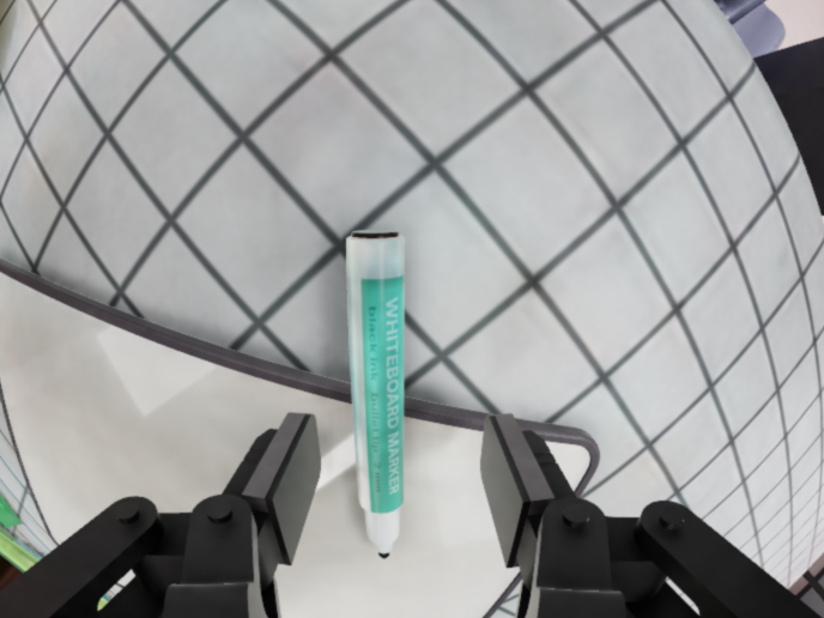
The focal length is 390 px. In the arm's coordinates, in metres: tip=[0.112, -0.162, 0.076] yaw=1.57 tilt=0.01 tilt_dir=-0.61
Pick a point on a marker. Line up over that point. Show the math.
Marker: at (380, 284)
Spot straight below the gripper: (400, 432)
Gap right in the picture ≈ -0.005 m
Gap up in the picture ≈ 0.044 m
Picture right, in the arm's axes = (cos(yaw), sin(yaw)) = (cos(1.57), sin(1.57)) = (0.001, 1.000)
Picture up, in the arm's axes = (-sin(yaw), cos(yaw)) = (-1.000, 0.001)
Move = gap right × picture right + gap up × picture up = -0.005 × (0.001, 1.000) + 0.044 × (-1.000, 0.001) = (-0.044, -0.005) m
New position = tip + move = (0.112, -0.162) + (-0.044, -0.005) = (0.068, -0.167) m
Length of the move = √((-0.044)² + (-0.005)²) = 0.044 m
Lined up before moving (within 0.02 m)? 0.044 ≥ 0.02, so no
